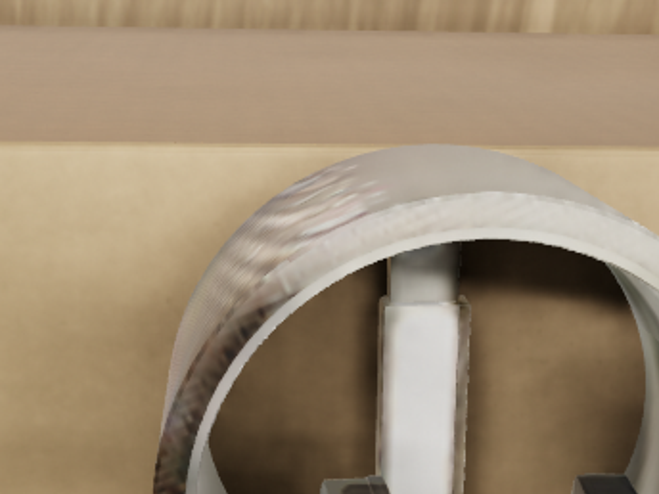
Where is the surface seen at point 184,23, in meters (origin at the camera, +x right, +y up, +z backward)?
(-0.051, 0.078, -0.466)

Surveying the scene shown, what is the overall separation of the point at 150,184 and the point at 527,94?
106mm

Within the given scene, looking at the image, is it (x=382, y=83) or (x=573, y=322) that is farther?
(x=382, y=83)

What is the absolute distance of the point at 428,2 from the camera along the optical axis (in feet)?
1.54

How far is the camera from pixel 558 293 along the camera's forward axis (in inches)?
8.83

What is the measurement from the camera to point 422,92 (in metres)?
0.29

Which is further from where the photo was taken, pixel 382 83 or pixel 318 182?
pixel 382 83

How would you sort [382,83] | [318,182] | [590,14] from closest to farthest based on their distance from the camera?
[318,182] < [382,83] < [590,14]

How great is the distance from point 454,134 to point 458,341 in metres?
0.04

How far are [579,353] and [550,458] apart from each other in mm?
20

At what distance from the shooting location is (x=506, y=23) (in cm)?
47.5

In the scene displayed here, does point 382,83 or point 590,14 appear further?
point 590,14

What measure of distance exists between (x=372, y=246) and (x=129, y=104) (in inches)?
4.28

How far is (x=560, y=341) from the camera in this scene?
0.23 metres

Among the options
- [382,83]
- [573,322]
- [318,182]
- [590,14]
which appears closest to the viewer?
[318,182]

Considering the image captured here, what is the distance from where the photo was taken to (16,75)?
0.31 metres

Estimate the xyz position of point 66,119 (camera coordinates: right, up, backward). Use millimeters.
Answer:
(-48, 23, -241)

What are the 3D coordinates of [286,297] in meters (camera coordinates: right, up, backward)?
(-0.006, -0.007, -0.170)

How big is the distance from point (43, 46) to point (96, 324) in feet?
0.59

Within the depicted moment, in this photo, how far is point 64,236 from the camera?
0.22 meters

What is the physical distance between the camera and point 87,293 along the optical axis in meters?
0.22

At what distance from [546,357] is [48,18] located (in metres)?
0.29

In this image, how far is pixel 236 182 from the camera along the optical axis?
21.7 centimetres
